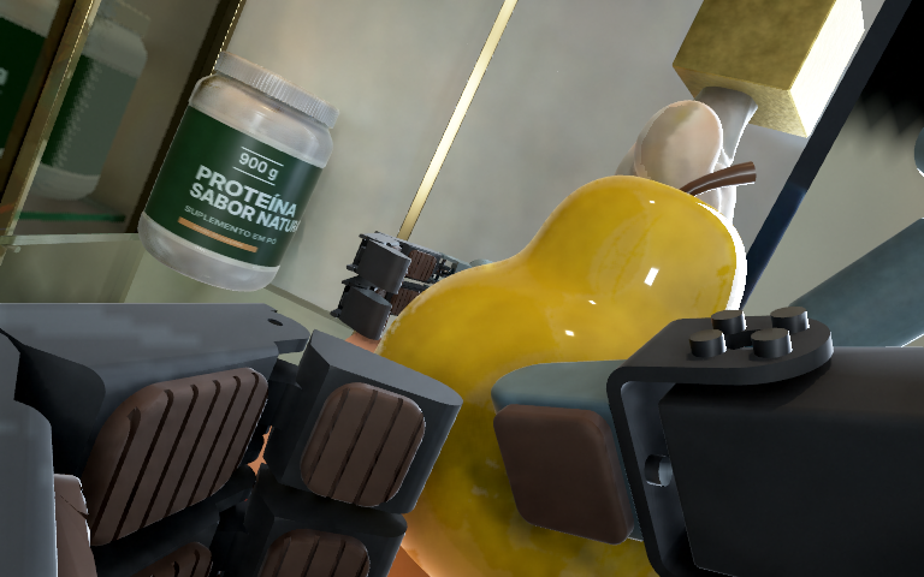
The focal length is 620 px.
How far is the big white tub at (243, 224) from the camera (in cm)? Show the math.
Actual size ≈ 16.7 cm
Opposite edges: (191, 277), (273, 97)
Apparent size = √((273 − 191)² + (277 − 97)²) = 198 px
Distance from the camera = focal length × actual size ÷ apparent size = 620 × 16.7 ÷ 198 = 52.3 cm
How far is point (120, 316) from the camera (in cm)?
7.0
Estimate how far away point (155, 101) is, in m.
0.567
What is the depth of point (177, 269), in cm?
52.8
